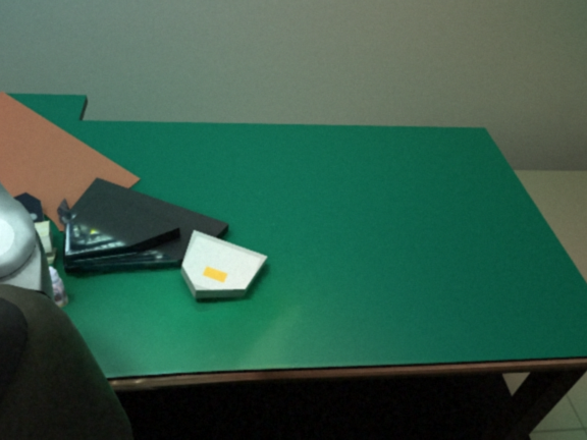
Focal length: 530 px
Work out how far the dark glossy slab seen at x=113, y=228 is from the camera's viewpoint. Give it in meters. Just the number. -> 0.83
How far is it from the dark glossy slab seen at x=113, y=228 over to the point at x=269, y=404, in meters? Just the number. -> 0.86
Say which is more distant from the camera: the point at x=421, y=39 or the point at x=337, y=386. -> point at x=421, y=39
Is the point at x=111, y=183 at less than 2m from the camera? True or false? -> true
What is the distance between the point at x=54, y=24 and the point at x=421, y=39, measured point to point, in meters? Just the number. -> 1.26
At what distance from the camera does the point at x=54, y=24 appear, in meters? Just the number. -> 1.74
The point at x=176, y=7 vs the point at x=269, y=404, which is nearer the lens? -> point at x=269, y=404
